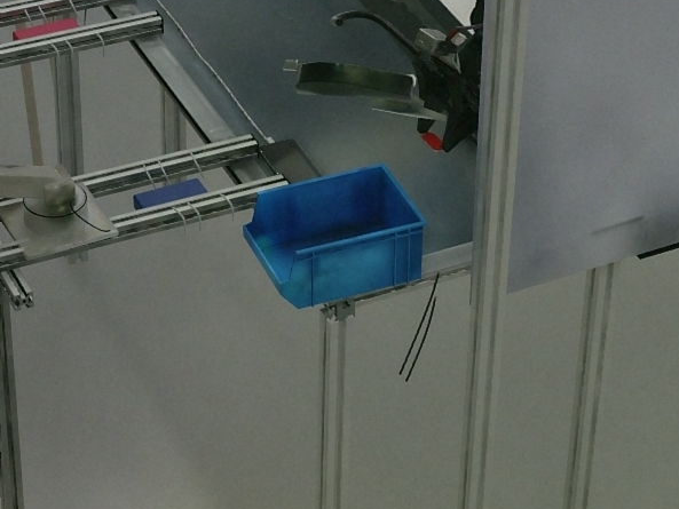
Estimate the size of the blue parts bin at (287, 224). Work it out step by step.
Physical size ≈ 25.6 cm
Edges: (256, 256), (423, 217)
Size in the image = sqrt((423 - 256)^2 + (256 - 217)^2) = 171 px
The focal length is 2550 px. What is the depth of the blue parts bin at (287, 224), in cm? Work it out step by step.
Distance from the camera = focal length * physical size / size in the image = 2550 * 25.6 / 171 = 381.8 cm
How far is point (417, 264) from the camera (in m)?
3.854
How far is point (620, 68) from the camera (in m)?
3.826
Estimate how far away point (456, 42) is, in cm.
373.3
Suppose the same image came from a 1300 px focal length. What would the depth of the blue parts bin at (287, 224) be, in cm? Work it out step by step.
Distance from the camera = focal length * physical size / size in the image = 1300 * 25.6 / 171 = 194.6 cm
